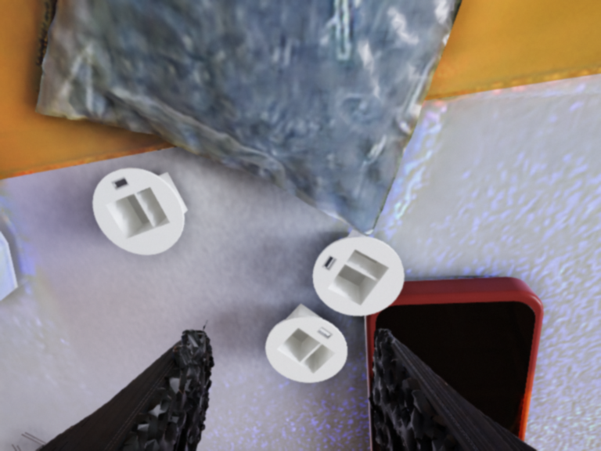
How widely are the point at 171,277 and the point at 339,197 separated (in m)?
0.083

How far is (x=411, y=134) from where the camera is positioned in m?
0.119

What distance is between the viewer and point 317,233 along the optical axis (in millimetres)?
154

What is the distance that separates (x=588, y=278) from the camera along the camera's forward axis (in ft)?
0.500

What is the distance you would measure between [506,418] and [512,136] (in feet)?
0.371

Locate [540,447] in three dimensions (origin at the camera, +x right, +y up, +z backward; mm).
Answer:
(114, -105, -189)

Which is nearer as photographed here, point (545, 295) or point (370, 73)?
point (370, 73)

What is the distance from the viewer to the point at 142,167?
150 millimetres

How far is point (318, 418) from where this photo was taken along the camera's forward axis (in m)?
0.193

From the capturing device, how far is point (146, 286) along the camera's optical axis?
171mm

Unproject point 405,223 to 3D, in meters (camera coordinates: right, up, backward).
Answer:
(0.040, 0.001, -0.150)

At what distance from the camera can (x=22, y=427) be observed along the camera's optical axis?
0.704 ft

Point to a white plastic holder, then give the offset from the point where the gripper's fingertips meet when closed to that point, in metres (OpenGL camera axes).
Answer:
[134, 216], offset (-0.061, 0.035, -0.053)

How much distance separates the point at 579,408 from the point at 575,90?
0.140 metres

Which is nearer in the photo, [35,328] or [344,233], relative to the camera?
[344,233]

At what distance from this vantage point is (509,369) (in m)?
0.153

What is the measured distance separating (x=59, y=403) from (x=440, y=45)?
0.236 metres

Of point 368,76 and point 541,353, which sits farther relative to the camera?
point 541,353
